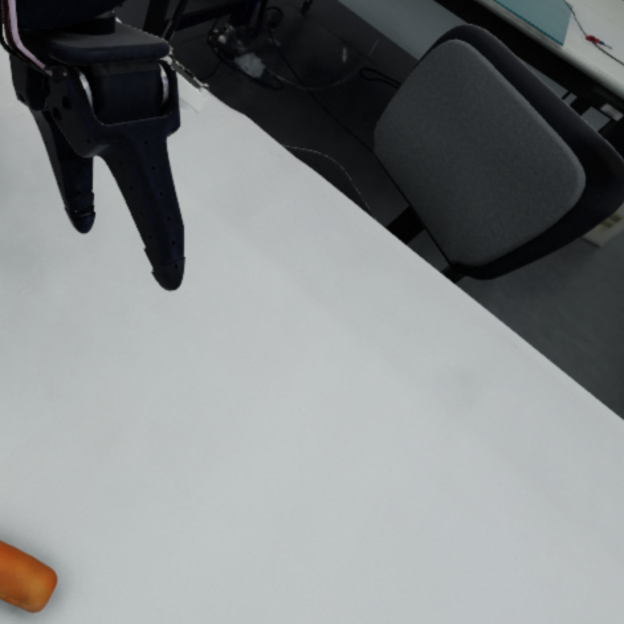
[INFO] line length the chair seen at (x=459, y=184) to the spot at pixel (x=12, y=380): 970 mm.
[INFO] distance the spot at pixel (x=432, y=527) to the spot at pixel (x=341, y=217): 227 mm.
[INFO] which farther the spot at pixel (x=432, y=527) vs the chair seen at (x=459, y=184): The chair seen at (x=459, y=184).
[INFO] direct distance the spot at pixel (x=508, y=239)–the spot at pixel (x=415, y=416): 740 mm.
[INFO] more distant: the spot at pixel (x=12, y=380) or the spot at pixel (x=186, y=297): The spot at pixel (x=186, y=297).
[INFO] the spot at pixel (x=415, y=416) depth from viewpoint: 337 mm.
